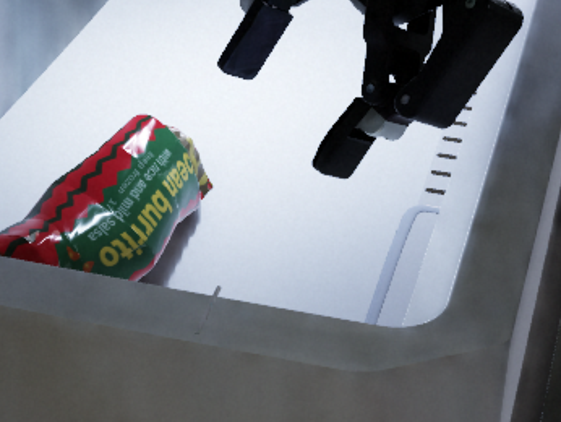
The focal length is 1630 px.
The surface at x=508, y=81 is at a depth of 74.1 cm.
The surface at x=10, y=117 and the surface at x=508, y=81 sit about 29.4 cm from each other.
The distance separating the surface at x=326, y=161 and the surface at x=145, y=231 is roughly 11.3 cm.
